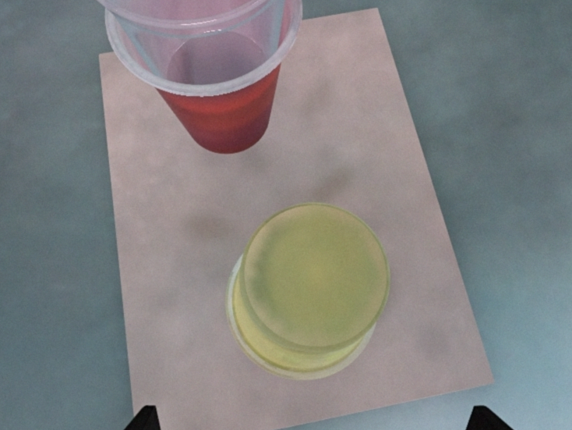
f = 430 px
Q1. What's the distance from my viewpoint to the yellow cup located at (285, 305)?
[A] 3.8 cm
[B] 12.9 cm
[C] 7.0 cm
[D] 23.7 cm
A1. [B] 12.9 cm

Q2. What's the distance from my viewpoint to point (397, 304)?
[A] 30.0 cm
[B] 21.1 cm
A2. [B] 21.1 cm

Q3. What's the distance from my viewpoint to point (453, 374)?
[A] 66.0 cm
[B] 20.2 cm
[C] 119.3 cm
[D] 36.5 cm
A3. [B] 20.2 cm

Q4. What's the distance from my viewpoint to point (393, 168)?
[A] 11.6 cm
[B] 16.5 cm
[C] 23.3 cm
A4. [C] 23.3 cm

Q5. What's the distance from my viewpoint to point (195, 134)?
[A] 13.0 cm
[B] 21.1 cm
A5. [B] 21.1 cm

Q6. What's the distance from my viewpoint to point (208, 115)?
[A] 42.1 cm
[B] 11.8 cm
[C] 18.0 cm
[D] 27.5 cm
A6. [C] 18.0 cm

